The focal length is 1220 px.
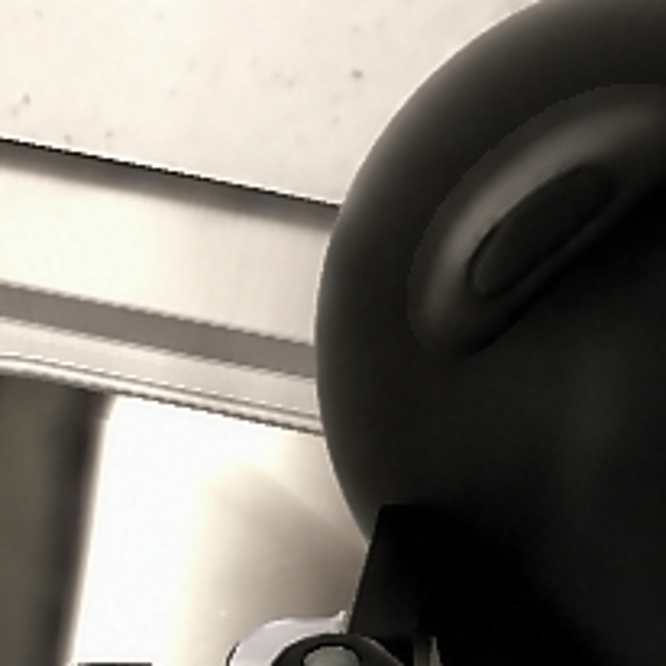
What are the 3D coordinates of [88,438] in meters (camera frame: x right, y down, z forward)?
(-0.076, 0.033, 0.404)

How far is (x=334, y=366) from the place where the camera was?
175 millimetres

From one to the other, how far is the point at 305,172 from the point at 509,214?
125mm

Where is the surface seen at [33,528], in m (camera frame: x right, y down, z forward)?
(-0.094, 0.062, 0.409)

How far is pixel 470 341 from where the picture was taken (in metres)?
0.145

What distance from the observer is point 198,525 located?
16.09 inches

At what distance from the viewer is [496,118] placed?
15.6 centimetres

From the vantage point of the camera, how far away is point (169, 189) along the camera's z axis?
0.250 meters

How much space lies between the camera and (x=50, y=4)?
9.77 inches

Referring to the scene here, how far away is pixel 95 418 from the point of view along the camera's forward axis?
40.2cm

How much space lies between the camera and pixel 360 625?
0.126 meters

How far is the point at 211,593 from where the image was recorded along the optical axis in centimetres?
41.4

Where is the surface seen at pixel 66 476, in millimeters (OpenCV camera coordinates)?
(-84, 46, 407)
